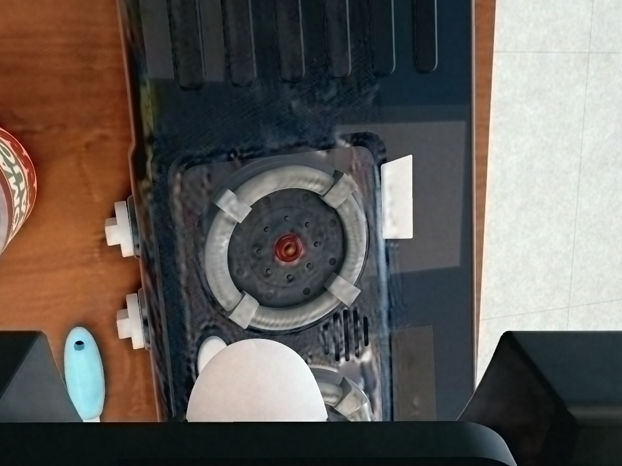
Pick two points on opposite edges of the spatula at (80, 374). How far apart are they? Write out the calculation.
Physical size: about 1.9 cm
Edge pixels: (65, 377), (103, 372)
Size in pixels = sqrt((103 - 65)^2 + (377 - 372)^2) = 38 px
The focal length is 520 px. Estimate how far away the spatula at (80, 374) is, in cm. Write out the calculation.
Depth = focal length * physical size / size in pixels = 520 * 1.9 / 38 = 26.0 cm
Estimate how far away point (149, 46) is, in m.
0.22
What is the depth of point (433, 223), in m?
0.27
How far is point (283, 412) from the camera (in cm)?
12.2
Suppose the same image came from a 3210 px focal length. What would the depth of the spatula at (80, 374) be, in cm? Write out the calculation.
Depth = focal length * physical size / size in pixels = 3210 * 1.9 / 38 = 160.5 cm
